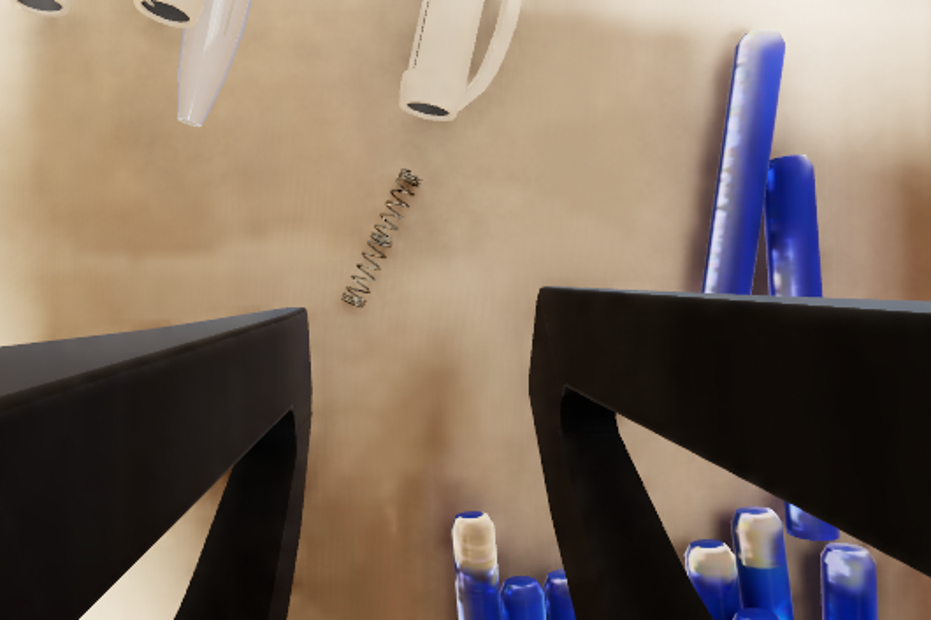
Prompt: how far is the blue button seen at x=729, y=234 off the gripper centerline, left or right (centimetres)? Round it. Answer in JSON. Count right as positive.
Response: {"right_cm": 5}

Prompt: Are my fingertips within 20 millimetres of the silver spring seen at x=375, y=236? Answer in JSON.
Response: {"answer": false}

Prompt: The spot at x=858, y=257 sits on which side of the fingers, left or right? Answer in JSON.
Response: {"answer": "right"}

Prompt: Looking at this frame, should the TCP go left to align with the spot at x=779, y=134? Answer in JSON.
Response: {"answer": false}

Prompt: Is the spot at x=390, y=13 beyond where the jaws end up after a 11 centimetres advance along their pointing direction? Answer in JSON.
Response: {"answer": false}

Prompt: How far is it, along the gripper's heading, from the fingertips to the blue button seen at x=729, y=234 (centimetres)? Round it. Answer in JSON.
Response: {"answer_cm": 2}

